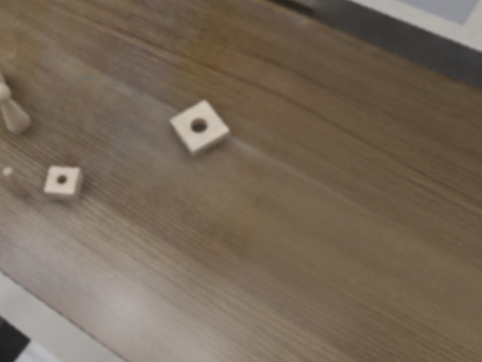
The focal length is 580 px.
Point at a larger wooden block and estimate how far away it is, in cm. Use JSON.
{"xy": [205, 116], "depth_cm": 57.1}
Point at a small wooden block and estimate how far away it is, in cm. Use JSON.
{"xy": [71, 184], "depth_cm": 54.9}
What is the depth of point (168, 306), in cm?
50.3
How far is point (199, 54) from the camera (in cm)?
61.7
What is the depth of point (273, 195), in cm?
53.7
